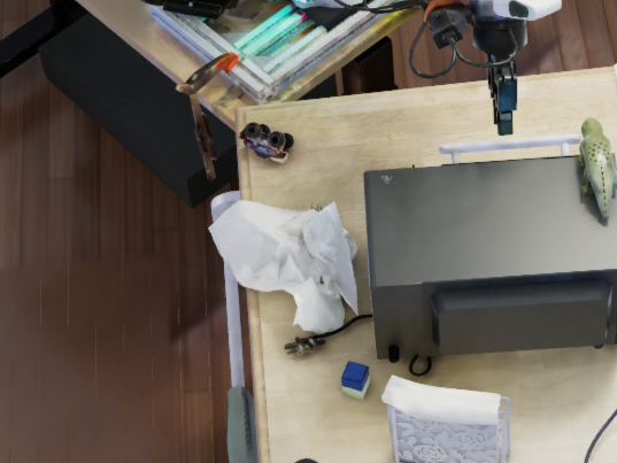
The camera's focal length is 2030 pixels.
How far from the dark grey oven at pixel (x=504, y=236) is pixel (x=356, y=171)? I need it in m. -> Around 0.42 metres.
How far from the crumpled white paper towel at pixel (x=315, y=239) is the napkin holder at pixel (x=467, y=445)? I need it in m. -> Around 0.43 metres.
How far from pixel (x=286, y=18) is pixel (x=378, y=357)? I need it in m. -> Around 0.72 metres.
How far from the toy monster truck at pixel (x=261, y=133) is pixel (x=159, y=234)? I need it in m. -> Around 1.11 metres.
How far from pixel (x=583, y=455) is pixel (x=186, y=254)? I need it in m. -> Around 1.54 metres.
What's the range from the camera to pixel (x=286, y=18)? I need it in m. -> Around 3.40 metres.
